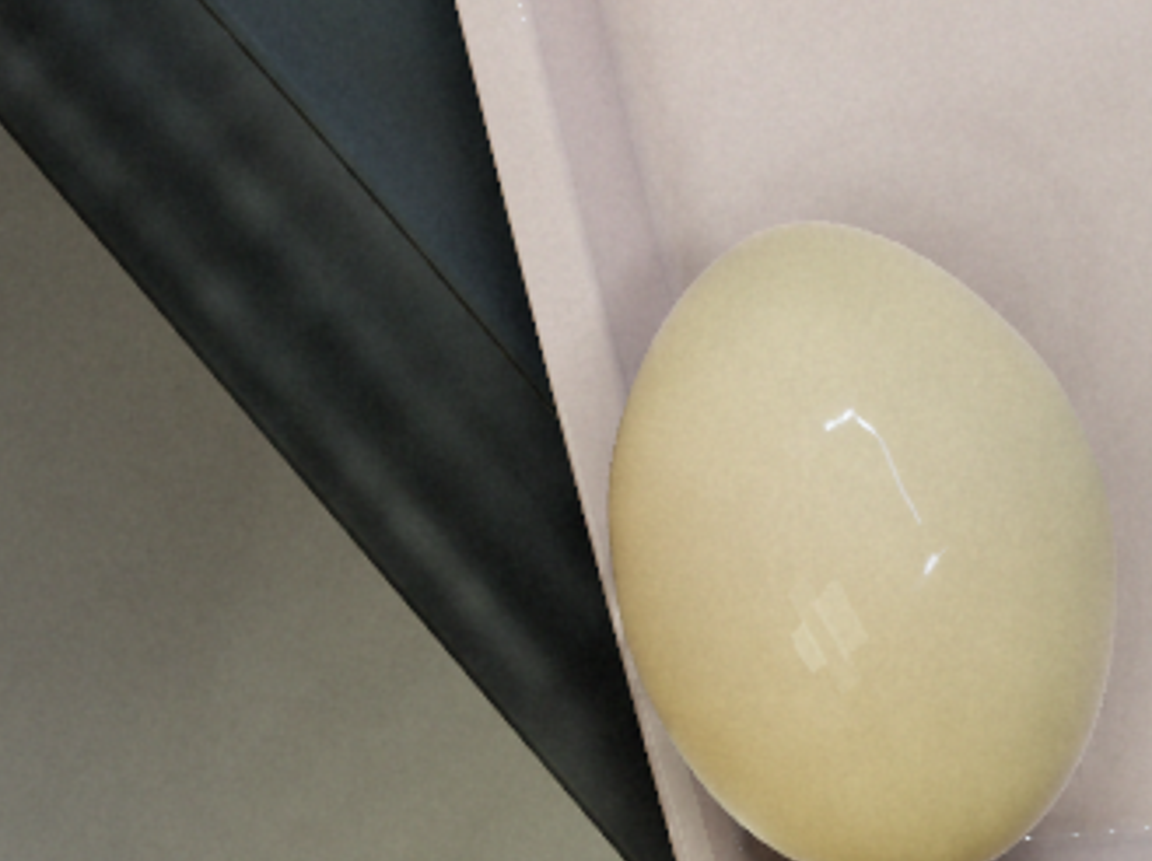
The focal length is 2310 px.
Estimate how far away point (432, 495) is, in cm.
22.6
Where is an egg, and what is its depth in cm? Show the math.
Position in the image: (810, 456)
Edges: (610, 553), (1116, 553)
Size in the image = 1116 - 610 = 506 px
True size: about 4.2 cm
Depth = focal length * true size / size in the image = 2310 * 4.2 / 506 = 19.2 cm
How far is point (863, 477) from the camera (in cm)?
17.9
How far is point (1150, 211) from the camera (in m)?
0.22
